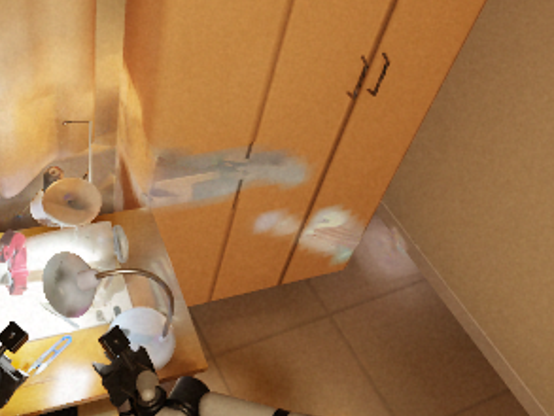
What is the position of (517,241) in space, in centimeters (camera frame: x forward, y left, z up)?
(223.7, -71.2, -9.6)

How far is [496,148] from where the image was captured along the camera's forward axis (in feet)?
7.210

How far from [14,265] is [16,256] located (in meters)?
0.018

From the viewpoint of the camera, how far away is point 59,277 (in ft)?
3.791

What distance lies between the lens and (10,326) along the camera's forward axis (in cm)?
114.6

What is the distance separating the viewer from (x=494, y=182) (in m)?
2.244

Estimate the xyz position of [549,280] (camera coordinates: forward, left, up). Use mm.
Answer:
(2178, -778, -208)

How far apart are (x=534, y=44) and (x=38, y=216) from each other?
4.594ft

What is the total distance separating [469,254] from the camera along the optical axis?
95.68 inches

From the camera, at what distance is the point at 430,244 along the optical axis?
2.591 metres

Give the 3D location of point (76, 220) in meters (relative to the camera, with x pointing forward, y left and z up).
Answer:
(1.266, 0.384, -0.025)

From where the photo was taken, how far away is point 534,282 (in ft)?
7.314

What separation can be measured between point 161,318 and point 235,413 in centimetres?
37.1

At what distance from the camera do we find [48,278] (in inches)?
45.45

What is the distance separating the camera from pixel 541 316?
2.244 meters
